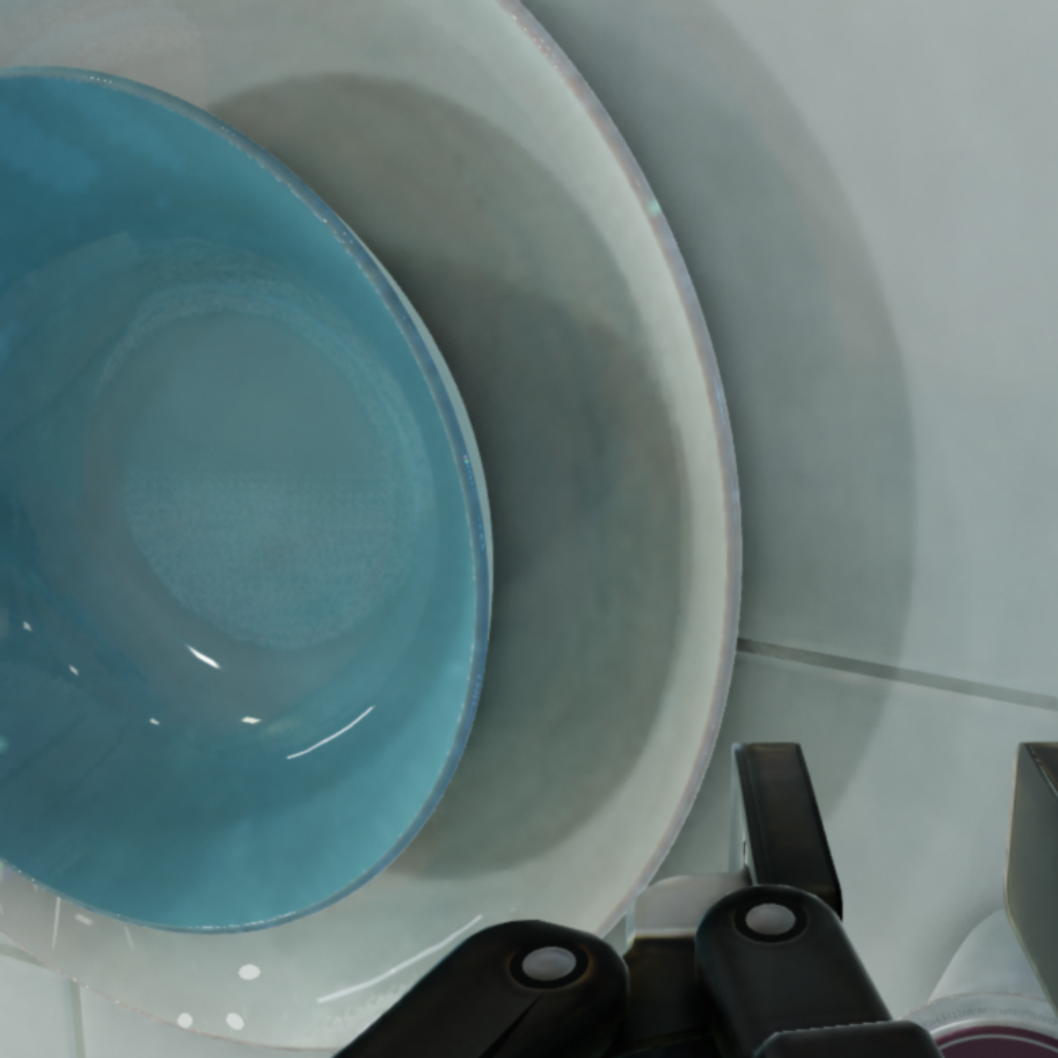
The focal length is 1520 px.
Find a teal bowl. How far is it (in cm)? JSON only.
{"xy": [49, 426], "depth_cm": 29.6}
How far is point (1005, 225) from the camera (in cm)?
23.2
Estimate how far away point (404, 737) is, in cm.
27.2
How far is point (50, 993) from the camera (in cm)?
36.4
